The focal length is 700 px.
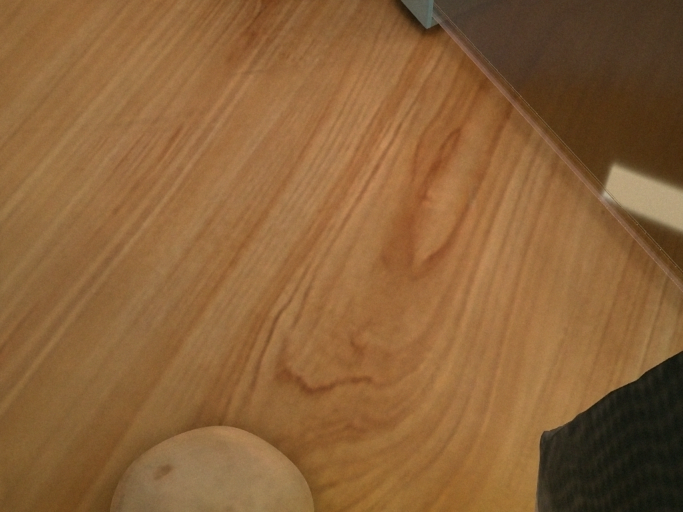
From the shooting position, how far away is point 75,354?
0.178 meters

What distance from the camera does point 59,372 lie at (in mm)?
176

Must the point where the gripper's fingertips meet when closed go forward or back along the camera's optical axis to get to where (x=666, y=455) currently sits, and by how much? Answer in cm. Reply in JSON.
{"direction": "back", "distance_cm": 2.8}

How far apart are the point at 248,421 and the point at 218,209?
61 mm

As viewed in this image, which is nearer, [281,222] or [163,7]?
[281,222]

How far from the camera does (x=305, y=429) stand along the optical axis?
16.7 cm

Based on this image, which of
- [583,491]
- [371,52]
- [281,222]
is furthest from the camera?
[371,52]

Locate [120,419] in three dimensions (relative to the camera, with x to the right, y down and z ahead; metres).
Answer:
(-0.053, 0.039, 0.170)

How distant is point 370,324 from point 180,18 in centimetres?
12.6

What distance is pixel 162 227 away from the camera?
7.68 inches

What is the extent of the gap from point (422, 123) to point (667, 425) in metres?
0.170

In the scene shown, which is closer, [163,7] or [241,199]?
[241,199]

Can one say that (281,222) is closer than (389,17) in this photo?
Yes

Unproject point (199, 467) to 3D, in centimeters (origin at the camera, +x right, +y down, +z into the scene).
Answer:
(-2.5, 3.8, 12.6)

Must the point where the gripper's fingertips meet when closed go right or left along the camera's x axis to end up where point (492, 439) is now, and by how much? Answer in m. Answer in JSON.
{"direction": "right", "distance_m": 0.048}

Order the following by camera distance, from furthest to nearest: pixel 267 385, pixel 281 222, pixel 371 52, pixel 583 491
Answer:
1. pixel 371 52
2. pixel 281 222
3. pixel 267 385
4. pixel 583 491

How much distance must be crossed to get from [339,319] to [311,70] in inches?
3.34

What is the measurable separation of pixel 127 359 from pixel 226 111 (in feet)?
0.266

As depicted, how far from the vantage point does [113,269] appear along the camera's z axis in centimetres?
18.9

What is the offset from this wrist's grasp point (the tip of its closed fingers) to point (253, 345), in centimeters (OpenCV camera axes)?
(-1.0, 0.7, 10.4)

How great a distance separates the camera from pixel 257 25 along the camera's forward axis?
0.230m

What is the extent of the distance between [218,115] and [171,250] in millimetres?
47

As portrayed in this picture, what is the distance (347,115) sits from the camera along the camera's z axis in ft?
0.693

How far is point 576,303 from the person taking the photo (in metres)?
0.180

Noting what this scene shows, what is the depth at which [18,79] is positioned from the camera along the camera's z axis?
0.731 ft

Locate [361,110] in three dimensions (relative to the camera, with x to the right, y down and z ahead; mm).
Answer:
(6, -44, 212)

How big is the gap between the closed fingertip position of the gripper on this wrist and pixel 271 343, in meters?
0.104
